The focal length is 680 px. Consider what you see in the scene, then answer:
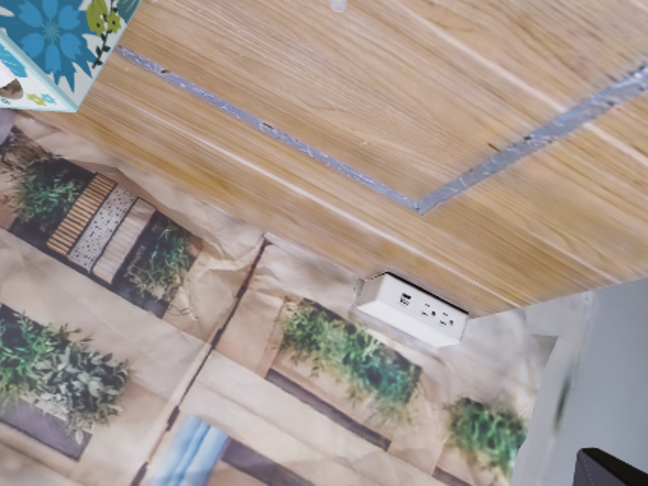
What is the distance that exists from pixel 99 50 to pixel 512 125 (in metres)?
0.328

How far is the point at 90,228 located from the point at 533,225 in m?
0.537

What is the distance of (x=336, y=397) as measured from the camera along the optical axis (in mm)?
917

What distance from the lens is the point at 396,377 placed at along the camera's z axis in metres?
0.968

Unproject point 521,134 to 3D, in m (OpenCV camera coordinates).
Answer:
(0.162, -0.089, 0.554)

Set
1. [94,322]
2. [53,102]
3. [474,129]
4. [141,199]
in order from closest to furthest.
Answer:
1. [53,102]
2. [474,129]
3. [94,322]
4. [141,199]

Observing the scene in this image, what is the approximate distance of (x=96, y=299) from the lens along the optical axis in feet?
2.765

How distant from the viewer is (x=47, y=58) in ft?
1.558

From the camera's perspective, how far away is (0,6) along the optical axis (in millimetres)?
439

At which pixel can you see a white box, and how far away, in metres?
(396, 309), 0.915 metres

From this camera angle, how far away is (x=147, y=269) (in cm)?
87.2

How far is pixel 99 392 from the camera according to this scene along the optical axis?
0.817 meters

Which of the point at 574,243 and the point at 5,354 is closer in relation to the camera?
the point at 574,243

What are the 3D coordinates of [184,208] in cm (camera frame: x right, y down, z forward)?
(-19.1, -4.7, 92.7)

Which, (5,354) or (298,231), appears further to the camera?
(298,231)

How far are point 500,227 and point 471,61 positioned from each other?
24.9cm

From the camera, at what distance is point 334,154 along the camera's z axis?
69.2 cm

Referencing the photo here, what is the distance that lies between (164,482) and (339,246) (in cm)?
36.5
